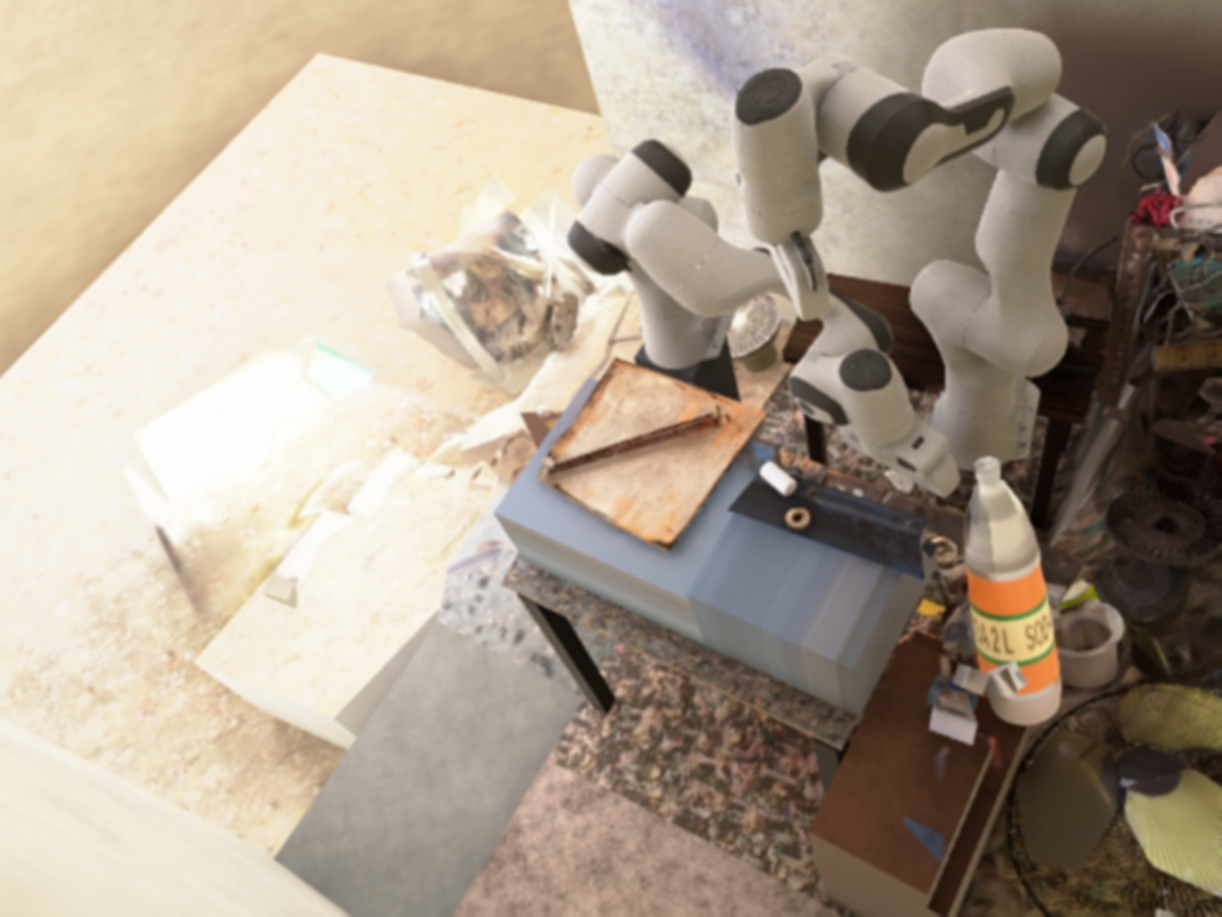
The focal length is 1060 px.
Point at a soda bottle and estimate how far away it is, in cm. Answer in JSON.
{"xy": [993, 532], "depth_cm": 147.4}
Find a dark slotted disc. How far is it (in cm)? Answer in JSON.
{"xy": [1194, 535], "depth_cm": 183.6}
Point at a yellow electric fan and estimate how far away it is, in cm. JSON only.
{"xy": [1060, 830], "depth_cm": 164.8}
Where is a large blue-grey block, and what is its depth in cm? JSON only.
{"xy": [583, 558], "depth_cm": 173.6}
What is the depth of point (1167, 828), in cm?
155.0
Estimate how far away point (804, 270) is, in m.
1.168
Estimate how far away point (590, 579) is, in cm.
180.8
